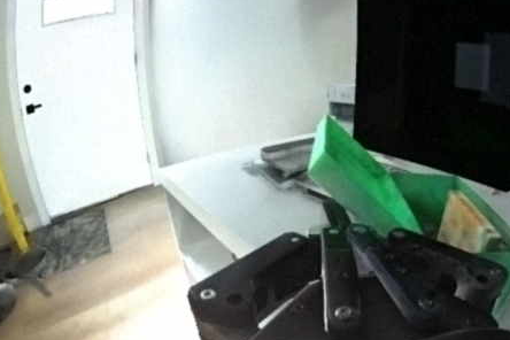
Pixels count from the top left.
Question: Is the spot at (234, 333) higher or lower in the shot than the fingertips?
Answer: lower

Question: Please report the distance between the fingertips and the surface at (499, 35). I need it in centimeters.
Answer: about 30.8 cm

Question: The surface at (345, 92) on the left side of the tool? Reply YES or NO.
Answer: NO

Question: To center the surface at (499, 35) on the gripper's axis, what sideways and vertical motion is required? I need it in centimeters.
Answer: right 22.5 cm; up 17.4 cm

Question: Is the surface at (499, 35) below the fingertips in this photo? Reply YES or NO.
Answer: NO

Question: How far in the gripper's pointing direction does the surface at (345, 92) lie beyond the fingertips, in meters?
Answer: about 0.411 m

